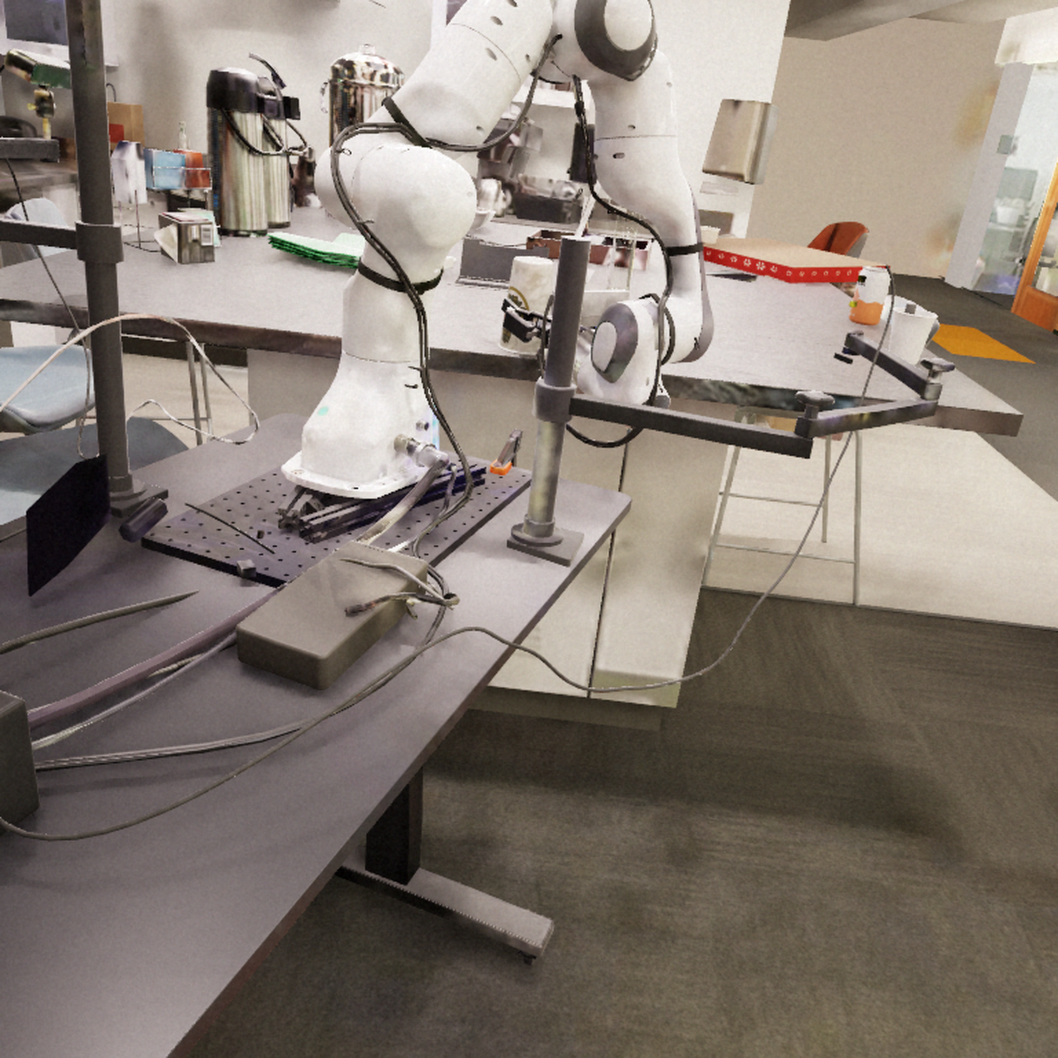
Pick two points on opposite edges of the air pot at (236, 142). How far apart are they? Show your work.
True size ≈ 18.7 cm
Edges: (206, 152), (284, 151)
Size in pixels = sqrt((284 - 206)^2 + (152 - 151)^2) = 78 px
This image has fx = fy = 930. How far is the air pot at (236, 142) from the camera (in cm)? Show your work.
Depth = focal length * true size / size in pixels = 930 * 18.7 / 78 = 223.0 cm
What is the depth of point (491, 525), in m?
1.20
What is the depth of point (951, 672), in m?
2.67
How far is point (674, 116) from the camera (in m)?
1.22
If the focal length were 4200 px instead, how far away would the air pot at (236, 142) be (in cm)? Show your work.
Depth = focal length * true size / size in pixels = 4200 * 18.7 / 78 = 1006.9 cm
